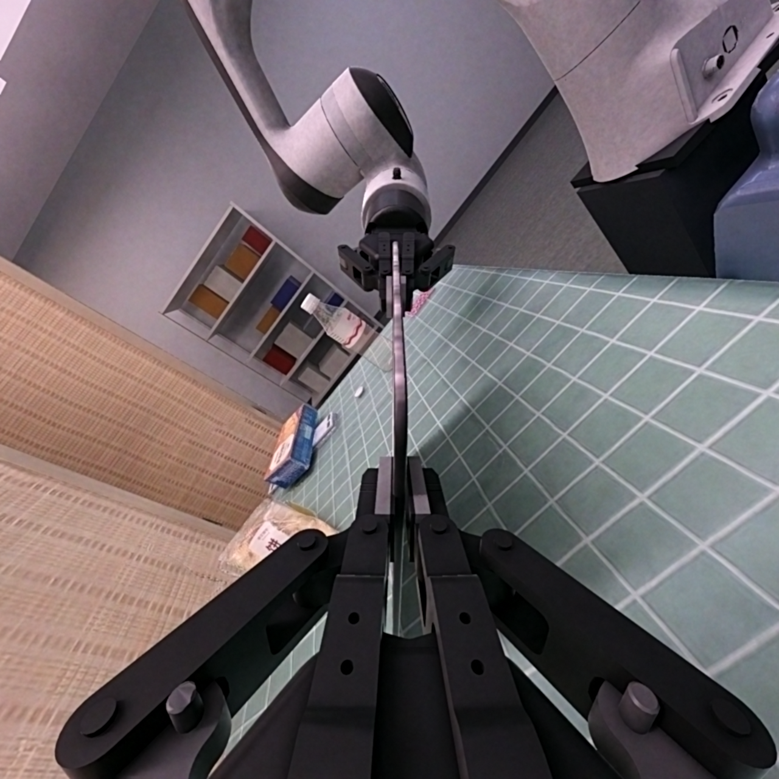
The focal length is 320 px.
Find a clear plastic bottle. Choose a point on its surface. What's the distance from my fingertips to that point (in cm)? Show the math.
Where the fingertips would meet: pixel (399, 484), depth ≈ 13.8 cm
Clear plastic bottle: pixel (369, 347), depth ≈ 64.6 cm
Forward = object depth - fingertip depth = 64.6 - 13.8 = 50.8 cm
Right of the fingertips ≈ -4.6 cm
Down from the fingertips ≈ -12.5 cm
Distance = √(forward² + right² + down²) = √(50.8² + (-4.6)² + (-12.5)²) = 52.5 cm
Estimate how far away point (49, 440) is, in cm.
81.4
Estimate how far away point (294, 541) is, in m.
0.094
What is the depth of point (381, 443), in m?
0.533
